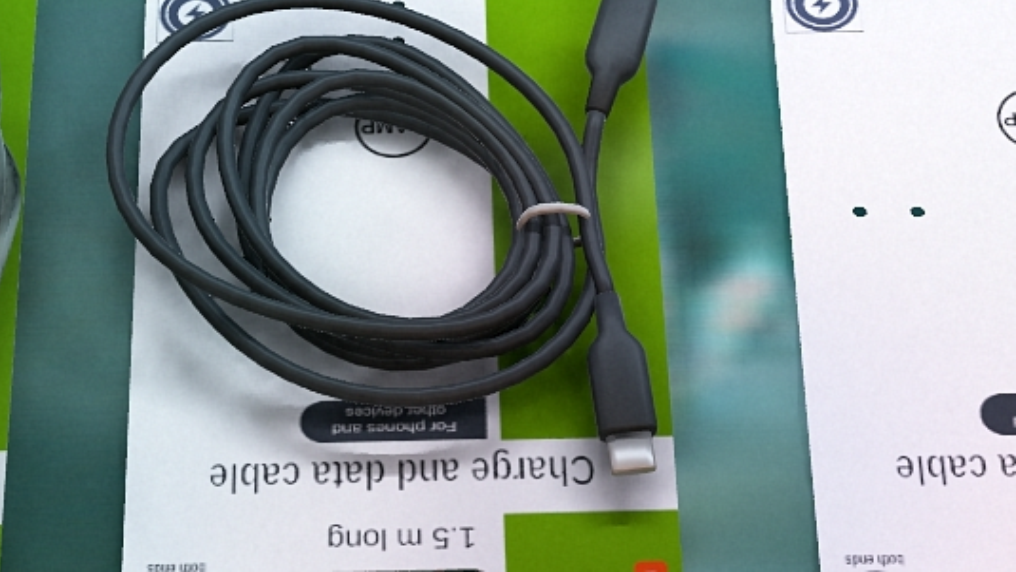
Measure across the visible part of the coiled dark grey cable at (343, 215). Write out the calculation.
True size ≈ 9.0 cm
Opposite edges: (119, 214), (599, 218)
Size in the image = √((599 - 119)² + (218 - 214)²) = 480 px
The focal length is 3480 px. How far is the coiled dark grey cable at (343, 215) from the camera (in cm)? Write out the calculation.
Depth = focal length · true size / size in the image = 3480 · 9.0 / 480 = 65.2 cm
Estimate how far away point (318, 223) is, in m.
0.669
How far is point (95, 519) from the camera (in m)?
0.632
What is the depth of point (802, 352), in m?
0.648
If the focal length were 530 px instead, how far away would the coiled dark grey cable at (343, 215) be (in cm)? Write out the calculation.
Depth = focal length · true size / size in the image = 530 · 9.0 / 480 = 9.9 cm
